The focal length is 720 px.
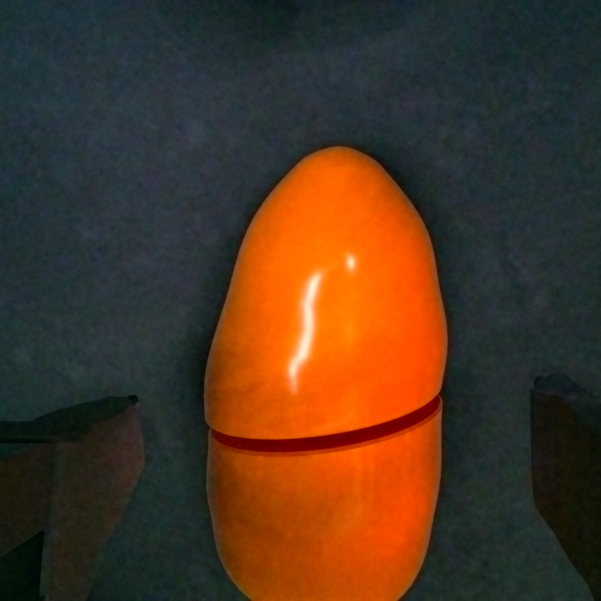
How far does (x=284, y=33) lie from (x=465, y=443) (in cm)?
8.1

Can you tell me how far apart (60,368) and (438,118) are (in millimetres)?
80

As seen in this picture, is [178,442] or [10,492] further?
[178,442]

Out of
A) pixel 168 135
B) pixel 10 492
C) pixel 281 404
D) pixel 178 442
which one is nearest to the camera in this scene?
pixel 10 492

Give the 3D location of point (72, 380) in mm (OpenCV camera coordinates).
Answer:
(-42, 15, 133)

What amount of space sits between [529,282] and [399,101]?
0.04 m

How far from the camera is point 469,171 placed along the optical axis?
0.12 meters

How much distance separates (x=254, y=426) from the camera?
0.10 m

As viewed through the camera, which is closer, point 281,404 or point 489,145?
point 281,404

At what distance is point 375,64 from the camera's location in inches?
4.47

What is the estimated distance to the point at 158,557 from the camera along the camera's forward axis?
0.15 meters

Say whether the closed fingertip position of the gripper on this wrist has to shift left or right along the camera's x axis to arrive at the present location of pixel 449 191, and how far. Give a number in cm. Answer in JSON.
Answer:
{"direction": "right", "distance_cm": 2.1}

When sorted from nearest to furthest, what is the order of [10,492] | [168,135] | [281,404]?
1. [10,492]
2. [281,404]
3. [168,135]

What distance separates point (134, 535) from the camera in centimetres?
14.5

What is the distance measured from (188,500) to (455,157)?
82mm

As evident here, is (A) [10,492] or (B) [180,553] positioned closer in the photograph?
(A) [10,492]

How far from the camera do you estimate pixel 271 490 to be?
99mm

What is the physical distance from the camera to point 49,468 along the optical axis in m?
0.08

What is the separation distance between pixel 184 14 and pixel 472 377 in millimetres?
79

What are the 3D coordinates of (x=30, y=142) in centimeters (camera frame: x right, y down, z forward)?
(-4.4, -2.6, 11.8)

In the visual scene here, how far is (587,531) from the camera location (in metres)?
0.09

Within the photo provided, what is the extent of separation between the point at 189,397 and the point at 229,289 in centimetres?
3.7

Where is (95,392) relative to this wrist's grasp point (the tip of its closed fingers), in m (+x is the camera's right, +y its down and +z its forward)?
(-0.042, -0.001, 0.023)

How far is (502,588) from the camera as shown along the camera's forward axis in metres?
0.15

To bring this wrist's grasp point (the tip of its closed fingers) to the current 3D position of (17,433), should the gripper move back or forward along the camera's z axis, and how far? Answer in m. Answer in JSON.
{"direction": "back", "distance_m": 0.026}

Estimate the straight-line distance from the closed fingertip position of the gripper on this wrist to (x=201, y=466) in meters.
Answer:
0.04

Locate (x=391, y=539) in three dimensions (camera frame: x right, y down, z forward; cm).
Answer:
(1.3, 3.3, 10.1)
